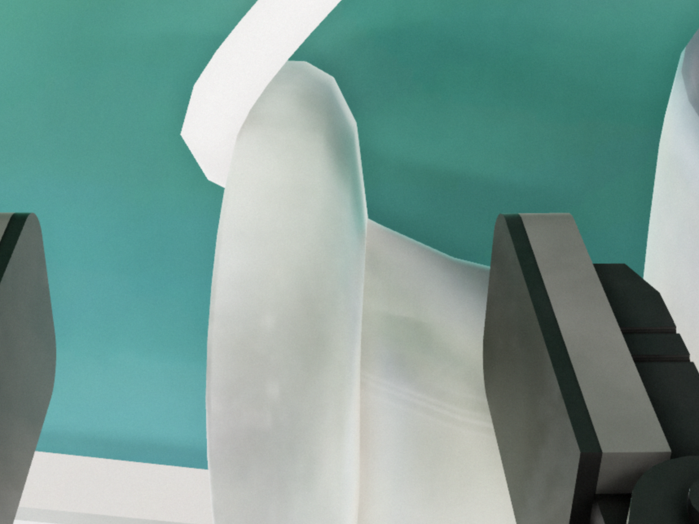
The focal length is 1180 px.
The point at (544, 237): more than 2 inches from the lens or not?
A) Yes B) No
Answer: A
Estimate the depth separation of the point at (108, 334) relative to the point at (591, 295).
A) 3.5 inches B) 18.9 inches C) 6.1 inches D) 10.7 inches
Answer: A
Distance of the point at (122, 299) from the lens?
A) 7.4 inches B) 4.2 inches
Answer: A
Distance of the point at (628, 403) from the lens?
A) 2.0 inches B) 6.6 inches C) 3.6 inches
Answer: C
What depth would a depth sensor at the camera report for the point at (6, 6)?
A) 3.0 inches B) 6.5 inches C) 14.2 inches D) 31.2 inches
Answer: B
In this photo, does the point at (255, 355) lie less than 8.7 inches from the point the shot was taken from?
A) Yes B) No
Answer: A
